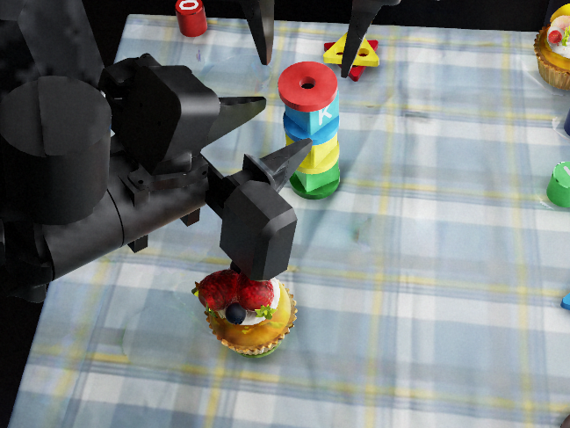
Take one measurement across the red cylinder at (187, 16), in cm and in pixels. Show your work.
Real size ≈ 2.8 cm
Opposite edges: (177, 19), (205, 13)
Size in pixels = √((205 − 177)² + (19 − 13)²) = 29 px
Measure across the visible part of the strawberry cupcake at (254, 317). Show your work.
Real size ≈ 6.3 cm
Opposite edges: (228, 269), (271, 348)
Size in pixels = √((271 − 228)² + (348 − 269)²) = 90 px
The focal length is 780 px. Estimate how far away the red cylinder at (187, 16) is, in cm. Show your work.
Depth = focal length × real size ÷ size in pixels = 780 × 2.8 ÷ 29 = 75.3 cm
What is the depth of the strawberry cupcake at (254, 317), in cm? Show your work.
Depth = focal length × real size ÷ size in pixels = 780 × 6.3 ÷ 90 = 54.6 cm
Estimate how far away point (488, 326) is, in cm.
59.0
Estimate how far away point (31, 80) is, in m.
0.873
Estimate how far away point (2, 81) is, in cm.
87.9
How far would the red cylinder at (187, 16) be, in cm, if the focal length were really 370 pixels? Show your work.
Depth = focal length × real size ÷ size in pixels = 370 × 2.8 ÷ 29 = 35.7 cm
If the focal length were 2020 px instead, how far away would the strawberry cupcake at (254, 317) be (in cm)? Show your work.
Depth = focal length × real size ÷ size in pixels = 2020 × 6.3 ÷ 90 = 141.4 cm
